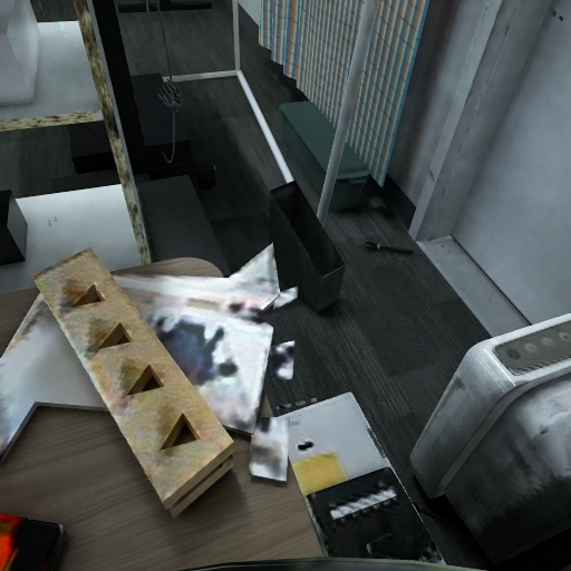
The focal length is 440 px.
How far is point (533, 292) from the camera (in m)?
1.301
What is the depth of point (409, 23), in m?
1.235
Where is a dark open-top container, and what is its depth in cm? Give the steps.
Position in the image: (311, 255)
Edges: (269, 199), (331, 303)
Size in pixels = √((331 - 269)² + (303 - 199)²) = 121 px
Physical size ≈ 36.2 cm
Distance = focal length × physical size / size in pixels = 440 × 36.2 / 121 = 131.6 cm
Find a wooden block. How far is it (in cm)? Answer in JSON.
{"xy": [176, 474], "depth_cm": 26.9}
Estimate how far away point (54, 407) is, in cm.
34.2
